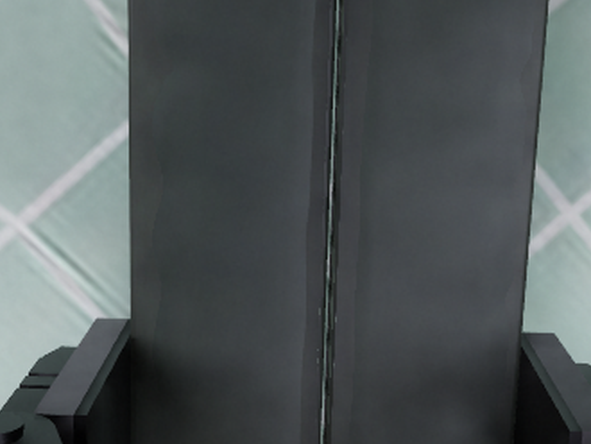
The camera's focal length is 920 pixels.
How far is the surface at (328, 117) away from the surface at (532, 111)? Roughly is fine. Answer: 1 inch
What's the camera's distance to the surface at (511, 335)? Roughly is fine. Answer: 6 inches
Checking: how far is the surface at (115, 122) from my camera right now? Roughly is fine. Answer: 8 inches
Looking at this photo, what's the depth of the surface at (328, 117)? Roughly is fine. Answer: 5 inches
Looking at this photo, what's the depth of the surface at (353, 81)? Roughly is fine. Answer: 5 inches
Estimate how far from the lens the surface at (133, 274) is. Roughly is fine. Answer: 5 inches
Straight-line distance, the surface at (115, 122) to the surface at (353, 81)? Roughly is fine. Answer: 3 inches
